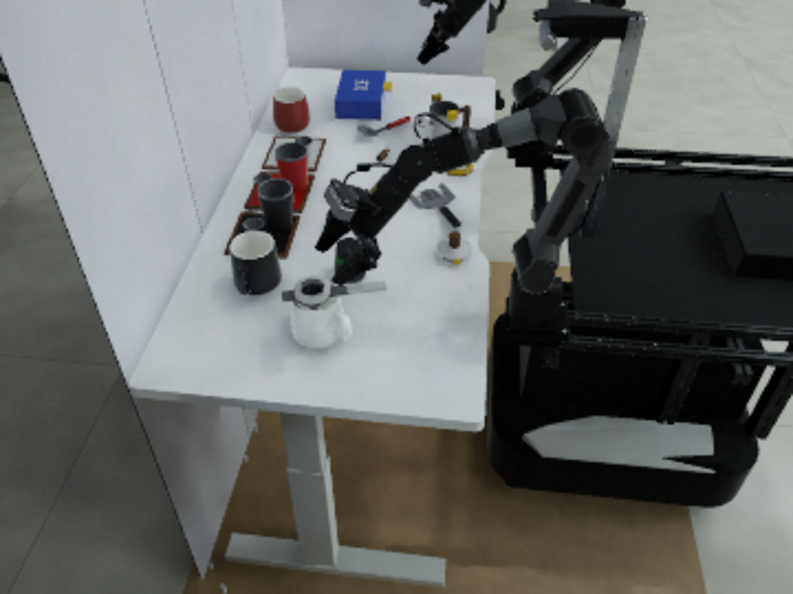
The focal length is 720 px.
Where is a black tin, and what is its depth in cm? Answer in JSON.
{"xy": [283, 190], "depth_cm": 149.5}
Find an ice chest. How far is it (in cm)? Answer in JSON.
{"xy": [362, 93], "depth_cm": 185.0}
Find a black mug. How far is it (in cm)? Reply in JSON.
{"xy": [250, 245], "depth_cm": 139.3}
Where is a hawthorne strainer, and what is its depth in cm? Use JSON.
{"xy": [430, 194], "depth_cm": 159.6}
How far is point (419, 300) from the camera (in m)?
1.354
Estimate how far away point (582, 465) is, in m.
1.722
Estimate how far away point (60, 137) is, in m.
0.959
